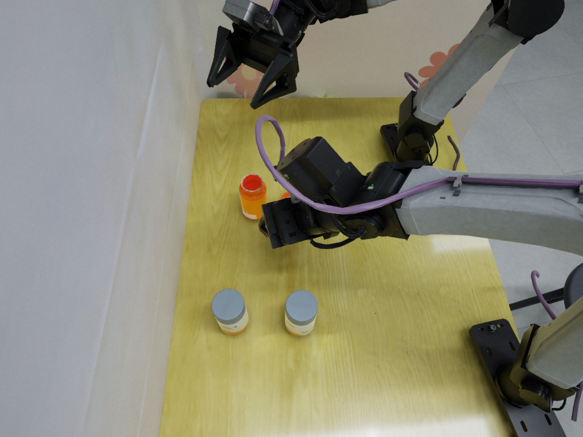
### What depth does the camera see the grey jar lid at [296, 309] at? Round it.
Somewhere near 24in.

### Work out how far the orange vitamin bottle at [249, 194] is from the camera's viewpoint. Round it.
Close to 28in.

### Tell me the distance from the viewpoint to the vitamin jar lid at [230, 301]. Round it.
About 24in.

### How far into the scene is pixel [219, 65], counting from the camera? Round it.
Somewhere near 22in.

### Distance, the orange vitamin bottle at [249, 194] to the vitamin jar lid at [230, 301]? Round it.
Around 8in.

### Give me the direct distance from the grey jar lid at [296, 309] to pixel [480, 213]. Round it.
About 13in, straight-line.

### Give me the range from the camera to pixel [564, 127]. Round it.
I'd estimate 76in.

### Range to pixel [531, 296]? Round it.
Roughly 59in from the viewpoint.

